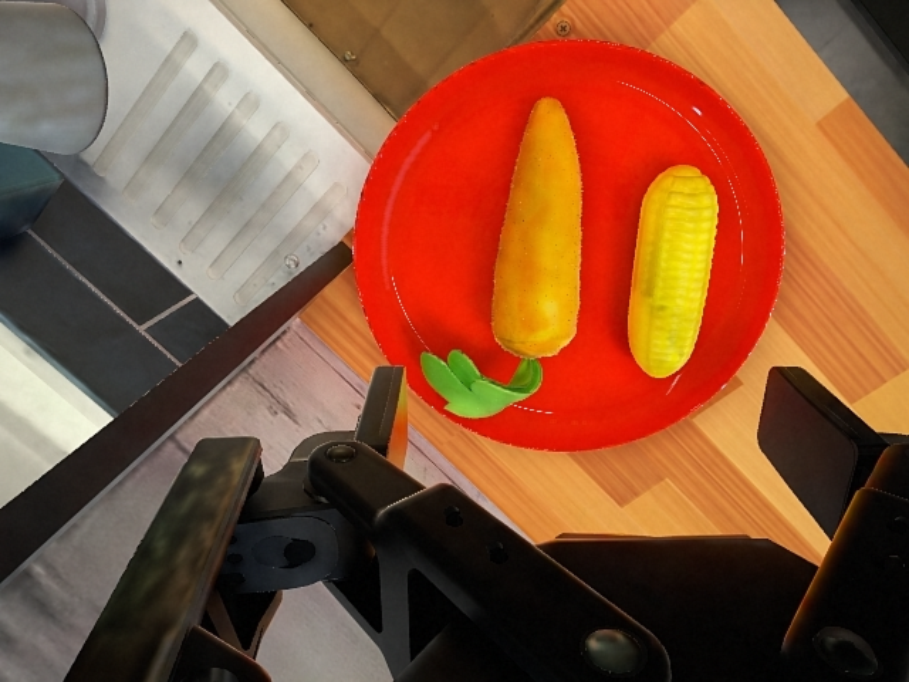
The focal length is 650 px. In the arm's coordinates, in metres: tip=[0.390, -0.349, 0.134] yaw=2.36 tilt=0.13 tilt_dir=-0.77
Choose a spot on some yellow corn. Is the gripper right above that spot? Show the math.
Yellow corn: pixel (683, 249)
Spot straight below the gripper: (571, 261)
Offset right in the picture ~ 0.043 m
Offset up in the picture ~ 0.008 m
Picture right, in the arm's axes = (cos(yaw), sin(yaw)) = (cos(2.36), sin(2.36)) = (-0.710, 0.704)
Picture up, in the arm's axes = (-sin(yaw), cos(yaw)) = (-0.704, -0.710)
Move = offset right * picture right + offset up * picture up = 0.043 * (-0.710, 0.704) + 0.008 * (-0.704, -0.710) = (-0.036, 0.025) m
Target = tip + move = (0.390, -0.349) + (-0.036, 0.025) = (0.354, -0.324) m
Length of the move = sqrt((-0.036)**2 + 0.025**2) = 0.044 m
Lined up (within 0.02 m)? 0.044 >= 0.02, so no
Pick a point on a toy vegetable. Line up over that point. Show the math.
Toy vegetable: pixel (527, 245)
Spot straight below the gripper: (571, 261)
Offset right in the picture ~ -0.018 m
Offset up in the picture ~ 0.008 m
Picture right, in the arm's axes = (cos(yaw), sin(yaw)) = (cos(2.36), sin(2.36)) = (-0.710, 0.704)
Picture up, in the arm's axes = (-sin(yaw), cos(yaw)) = (-0.704, -0.710)
Move = offset right * picture right + offset up * picture up = -0.018 * (-0.710, 0.704) + 0.008 * (-0.704, -0.710) = (0.007, -0.018) m
Target = tip + move = (0.390, -0.349) + (0.007, -0.018) = (0.397, -0.367) m
Length of the move = sqrt(0.007**2 + (-0.018)**2) = 0.019 m
Lined up already (within 0.02 m)? 0.019 < 0.02, so yes
